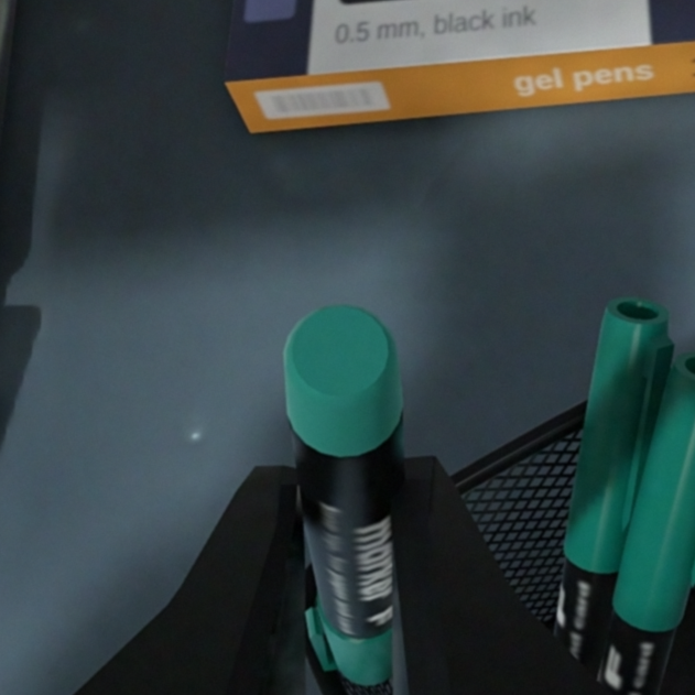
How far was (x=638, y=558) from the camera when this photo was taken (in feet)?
0.74

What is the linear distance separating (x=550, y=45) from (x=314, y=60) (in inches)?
2.80

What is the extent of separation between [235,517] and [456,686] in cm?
3.2

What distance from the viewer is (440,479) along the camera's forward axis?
125 mm

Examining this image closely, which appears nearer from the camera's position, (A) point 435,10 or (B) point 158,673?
(B) point 158,673

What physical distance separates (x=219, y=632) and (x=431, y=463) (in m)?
0.04

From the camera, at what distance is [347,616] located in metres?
0.16

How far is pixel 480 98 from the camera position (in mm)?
392

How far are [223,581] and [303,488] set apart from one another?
0.047 ft

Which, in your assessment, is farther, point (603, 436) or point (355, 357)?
point (603, 436)

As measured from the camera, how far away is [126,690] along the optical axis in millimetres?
94

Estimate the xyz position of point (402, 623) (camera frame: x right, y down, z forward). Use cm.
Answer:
(0.4, 2.1, 10.1)

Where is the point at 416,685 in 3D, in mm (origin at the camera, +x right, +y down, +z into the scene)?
(5, 24, 93)

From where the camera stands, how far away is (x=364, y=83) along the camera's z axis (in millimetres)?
393

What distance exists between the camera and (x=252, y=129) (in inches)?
16.48

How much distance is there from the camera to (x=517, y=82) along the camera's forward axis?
1.259ft

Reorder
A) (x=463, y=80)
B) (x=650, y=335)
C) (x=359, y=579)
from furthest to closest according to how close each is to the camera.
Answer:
(x=463, y=80) > (x=650, y=335) > (x=359, y=579)

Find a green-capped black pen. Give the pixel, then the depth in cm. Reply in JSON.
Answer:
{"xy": [338, 460], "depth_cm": 10.5}
